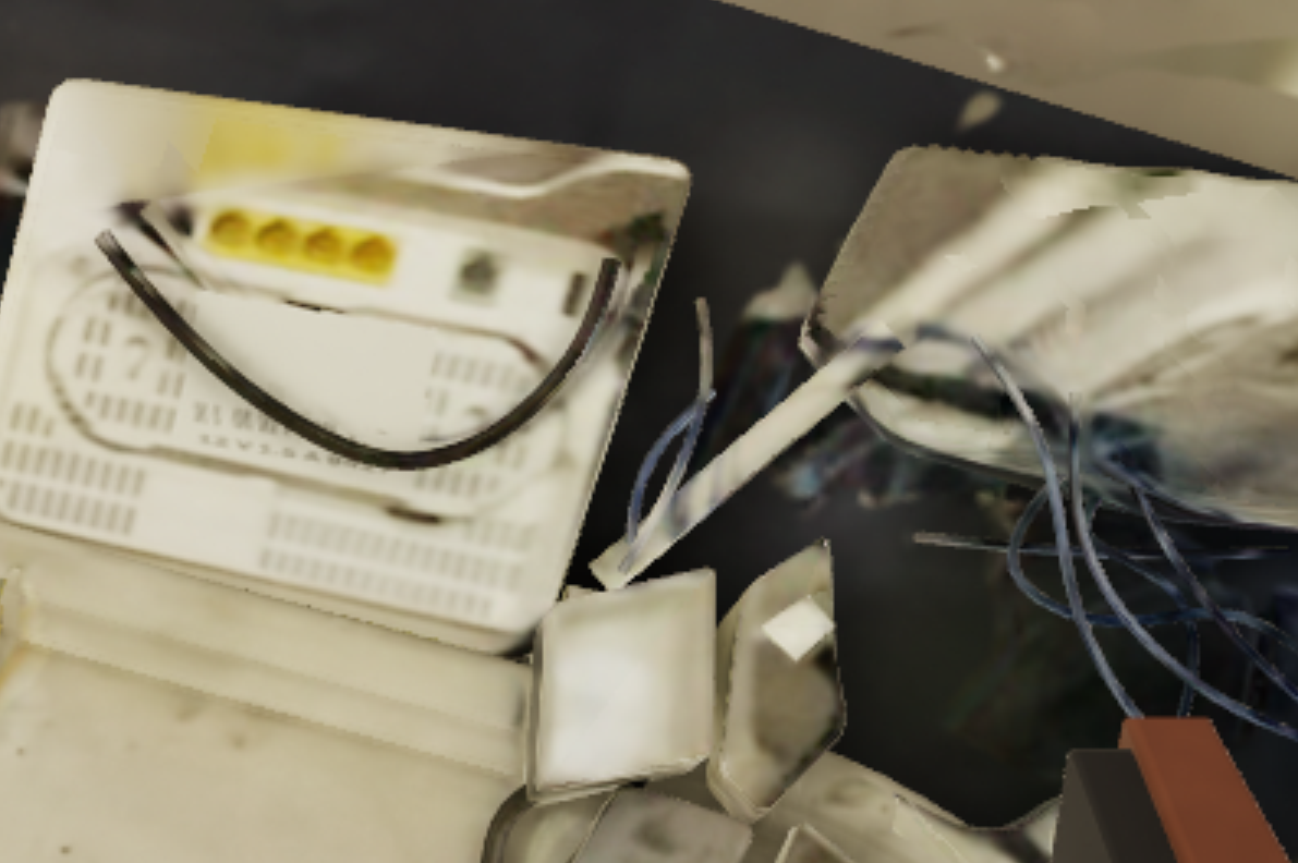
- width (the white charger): 6 centimeters.
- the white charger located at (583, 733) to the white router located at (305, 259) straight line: 18 centimeters.
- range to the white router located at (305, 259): 87 centimeters.
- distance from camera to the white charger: 81 centimeters.
